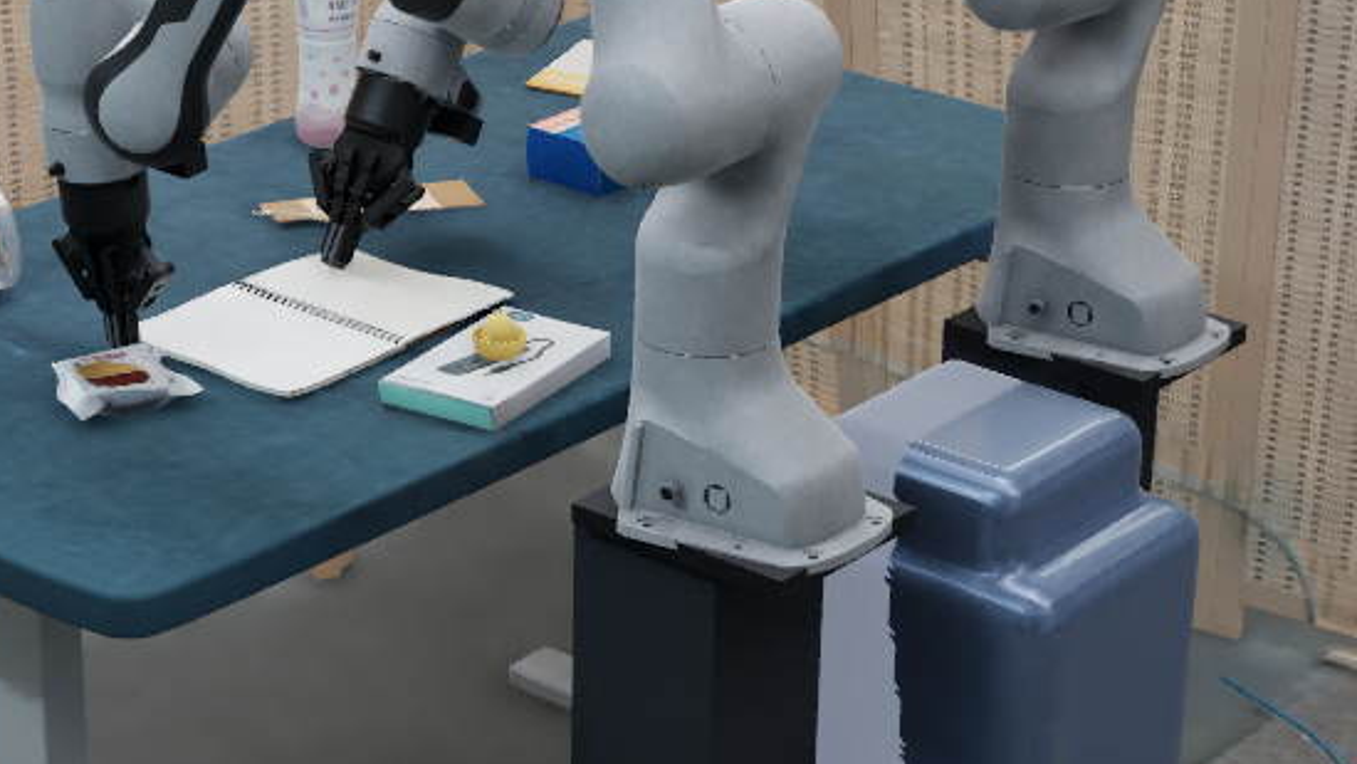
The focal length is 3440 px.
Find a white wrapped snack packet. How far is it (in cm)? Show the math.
Position in the image: (147, 377)
Opposite edges: (56, 397), (168, 370)
Apparent size = √((168 - 56)² + (397 - 370)²) = 115 px
Physical size ≈ 9.5 cm
Depth = focal length · physical size / apparent size = 3440 · 9.5 / 115 = 284.2 cm
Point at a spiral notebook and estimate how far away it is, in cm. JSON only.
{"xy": [369, 305], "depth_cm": 303.1}
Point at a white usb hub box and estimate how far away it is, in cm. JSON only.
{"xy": [554, 357], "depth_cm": 289.8}
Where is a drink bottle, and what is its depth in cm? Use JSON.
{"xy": [327, 8], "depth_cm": 337.5}
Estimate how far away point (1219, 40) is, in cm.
389.9
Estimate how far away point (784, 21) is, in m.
2.553
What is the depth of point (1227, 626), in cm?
413.7
